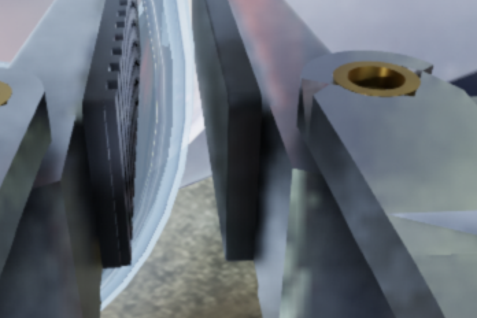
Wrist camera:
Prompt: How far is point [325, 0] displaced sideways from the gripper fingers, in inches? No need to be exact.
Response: 3 in to the right

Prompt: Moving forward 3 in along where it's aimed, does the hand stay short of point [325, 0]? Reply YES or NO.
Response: YES

